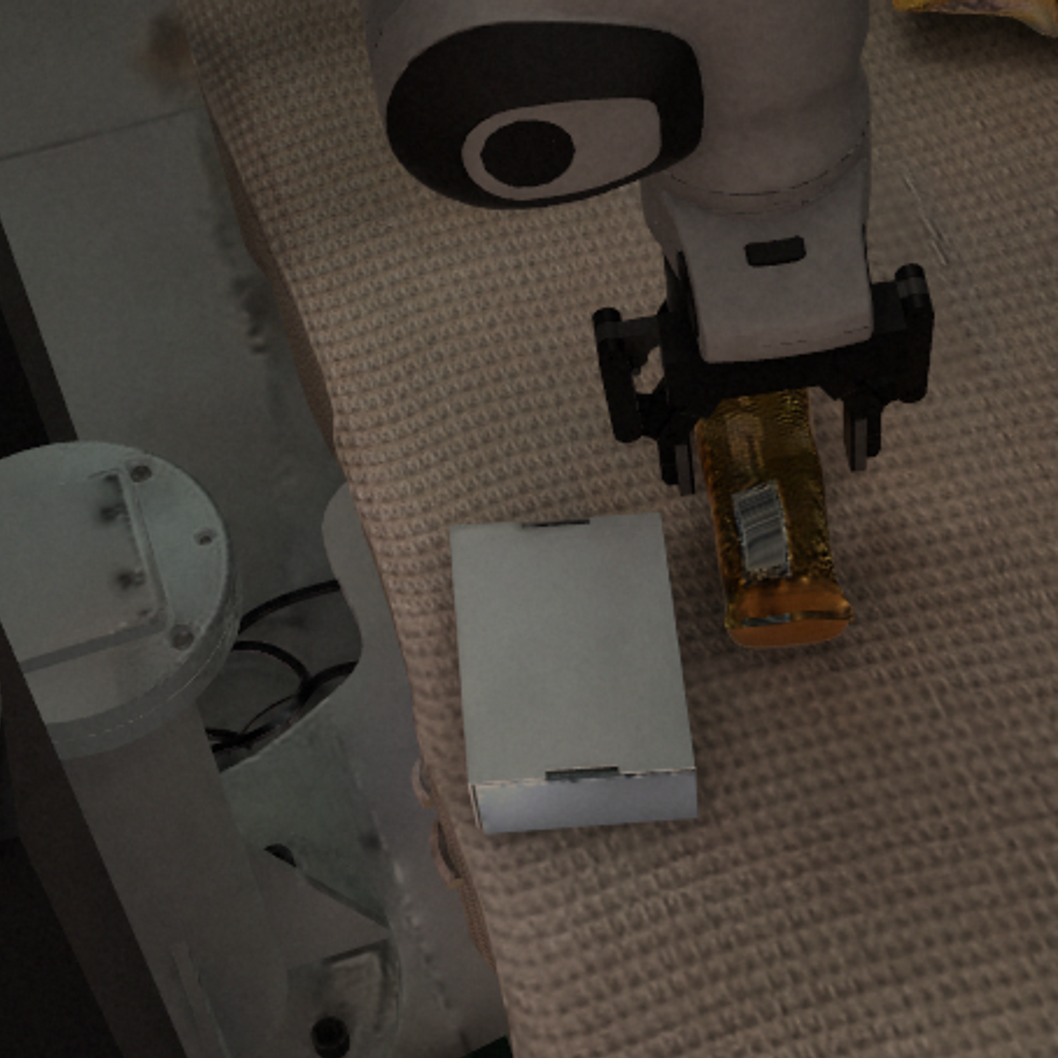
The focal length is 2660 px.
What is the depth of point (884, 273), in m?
1.258
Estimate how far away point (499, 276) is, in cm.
128.4
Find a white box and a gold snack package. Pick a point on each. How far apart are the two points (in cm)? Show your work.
White box: pixel (548, 644), depth ≈ 110.5 cm
Gold snack package: pixel (781, 560), depth ≈ 111.0 cm
Difference in the image plane ≈ 10.3 cm
Depth difference = 111.0 - 110.5 = 0.5 cm
Distance = √(difference in the image plane² + depth difference²) = √(10.3² + 0.5²) = 10.3 cm
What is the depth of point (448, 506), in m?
1.204
